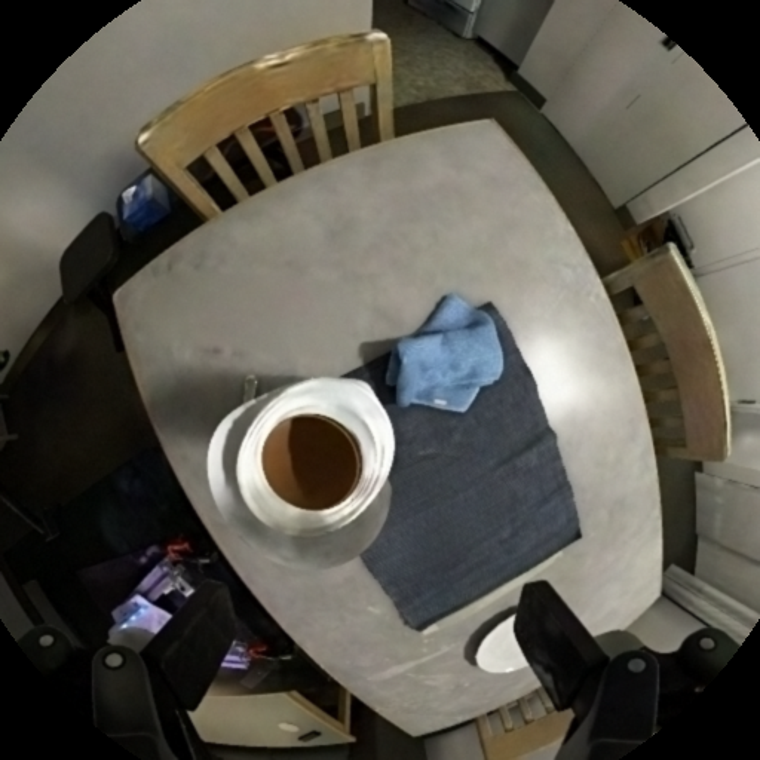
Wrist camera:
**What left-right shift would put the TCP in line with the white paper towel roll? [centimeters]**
left: 4.6

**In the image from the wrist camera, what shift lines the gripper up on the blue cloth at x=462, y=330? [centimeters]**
right: 10.0; up: 13.3

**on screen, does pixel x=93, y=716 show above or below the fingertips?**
below

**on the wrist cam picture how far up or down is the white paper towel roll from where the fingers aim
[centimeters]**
up: 3.0

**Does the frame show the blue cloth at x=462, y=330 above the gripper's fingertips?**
yes

